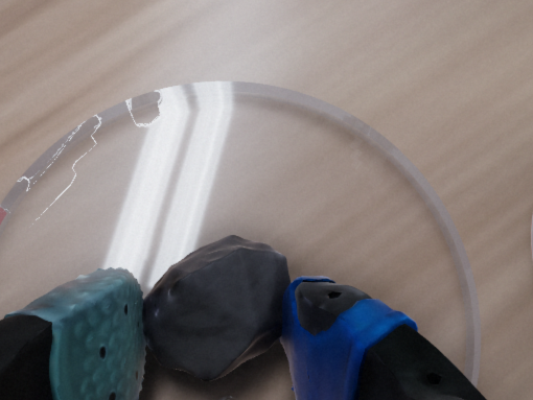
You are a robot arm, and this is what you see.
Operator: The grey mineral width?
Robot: 0.027 m.
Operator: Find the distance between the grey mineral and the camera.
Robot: 0.109 m.
